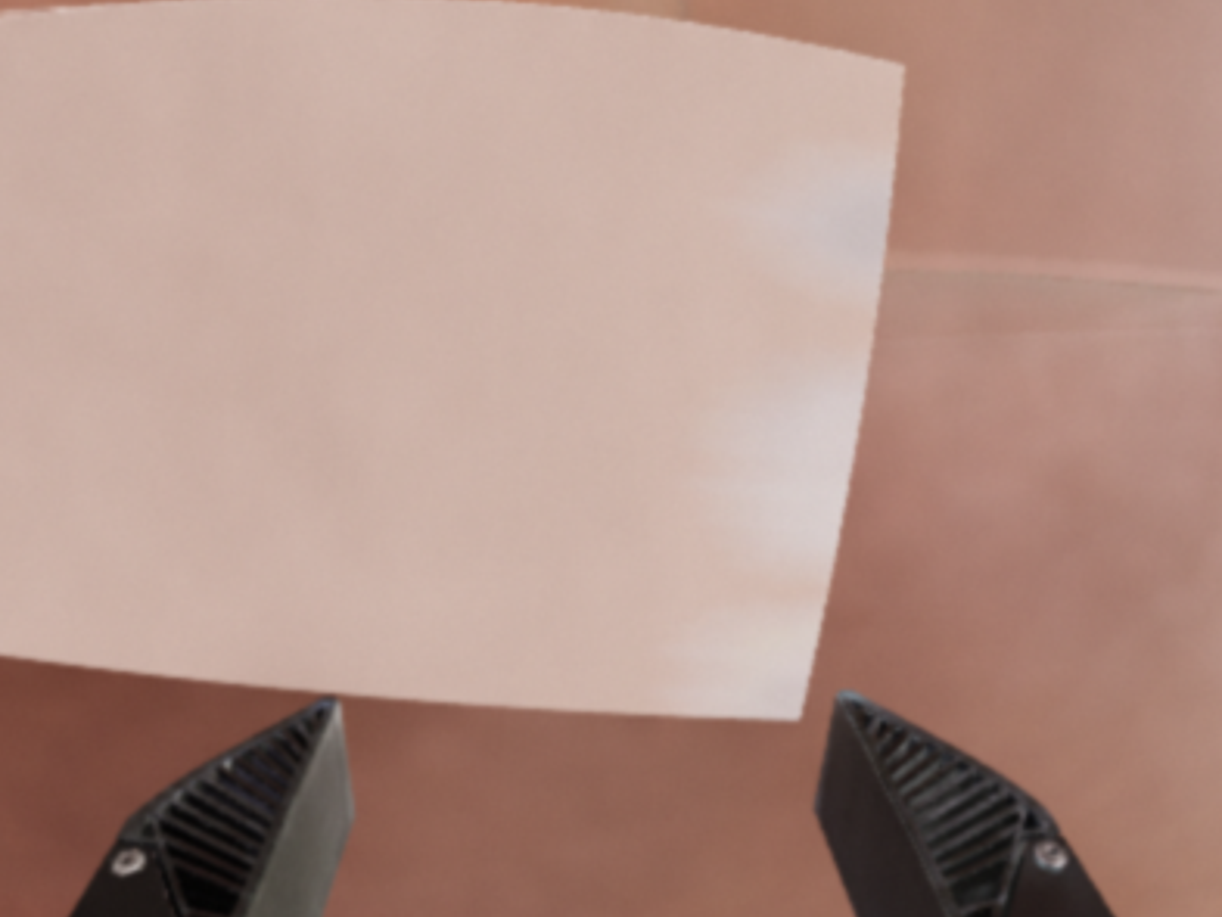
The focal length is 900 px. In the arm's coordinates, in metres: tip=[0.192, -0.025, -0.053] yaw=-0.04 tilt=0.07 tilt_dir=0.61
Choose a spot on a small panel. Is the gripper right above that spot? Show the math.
Small panel: pixel (256, 365)
Where the gripper would land: (577, 660)
Offset right in the image ≈ -0.066 m
Offset up in the image ≈ 0.065 m
Image right, in the arm's axes = (cos(yaw), sin(yaw)) = (cos(-0.04), sin(-0.04)) = (0.999, -0.040)
Image up, in the arm's axes = (-sin(yaw), cos(yaw)) = (0.040, 0.999)
Move = offset right × image right + offset up × image up = -0.066 × (0.999, -0.040) + 0.065 × (0.040, 0.999) = (-0.063, 0.068) m
Target = tip + move = (0.192, -0.025) + (-0.063, 0.068) = (0.129, 0.043) m
Distance to move = √((-0.063)² + 0.068²) = 0.093 m
Lined up (within 0.02 m)? 0.093 ≥ 0.02, so no
